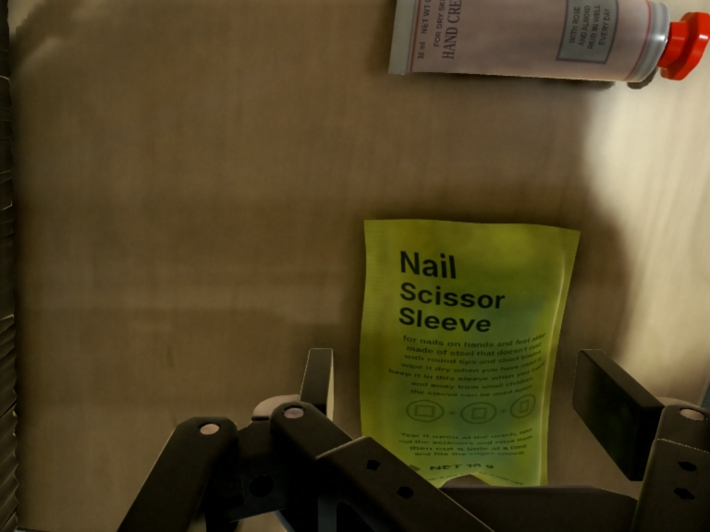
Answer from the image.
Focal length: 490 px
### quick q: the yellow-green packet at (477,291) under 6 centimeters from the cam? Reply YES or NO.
NO

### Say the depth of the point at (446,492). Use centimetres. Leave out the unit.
9.2

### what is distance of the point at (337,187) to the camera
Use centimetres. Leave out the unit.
15.3

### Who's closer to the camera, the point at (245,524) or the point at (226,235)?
point at (226,235)

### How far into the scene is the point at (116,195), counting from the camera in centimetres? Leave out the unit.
15.4

